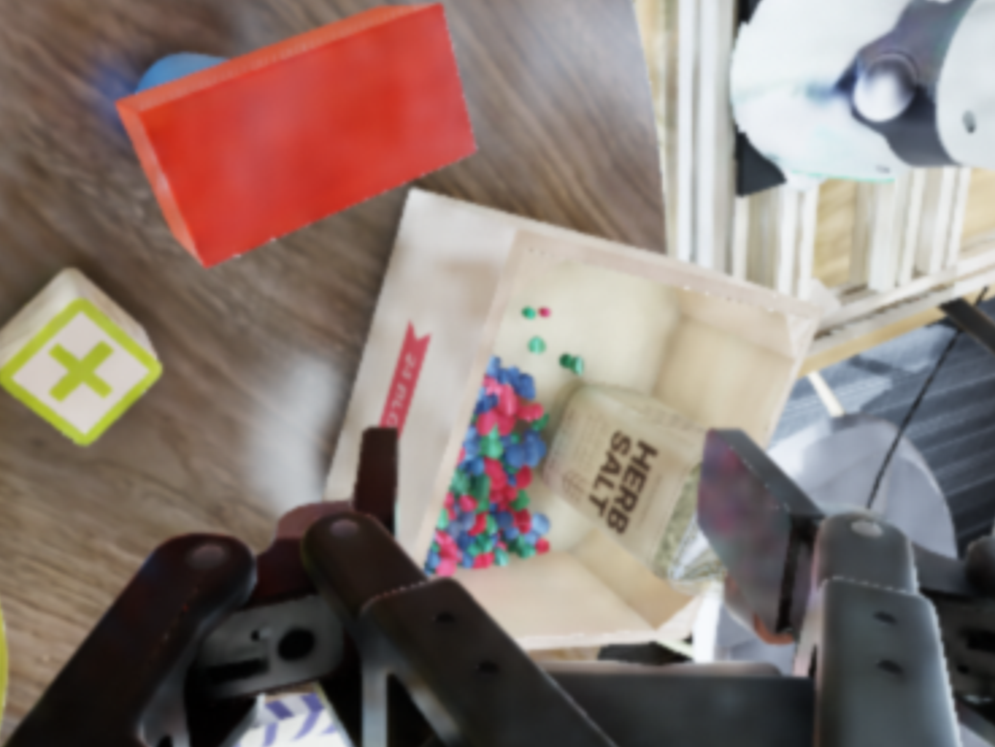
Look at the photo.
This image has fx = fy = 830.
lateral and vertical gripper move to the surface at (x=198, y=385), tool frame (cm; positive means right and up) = (-9.2, -1.6)
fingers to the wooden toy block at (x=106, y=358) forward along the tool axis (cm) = 4.6
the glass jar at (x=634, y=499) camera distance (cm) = 27.2
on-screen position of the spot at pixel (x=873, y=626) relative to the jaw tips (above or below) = below
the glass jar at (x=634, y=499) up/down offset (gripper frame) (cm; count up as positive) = -5.6
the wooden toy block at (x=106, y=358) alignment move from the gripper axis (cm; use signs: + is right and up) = (-10.4, 0.7)
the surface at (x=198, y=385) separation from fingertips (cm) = 12.8
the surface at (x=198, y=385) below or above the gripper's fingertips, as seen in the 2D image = above
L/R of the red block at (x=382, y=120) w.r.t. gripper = left
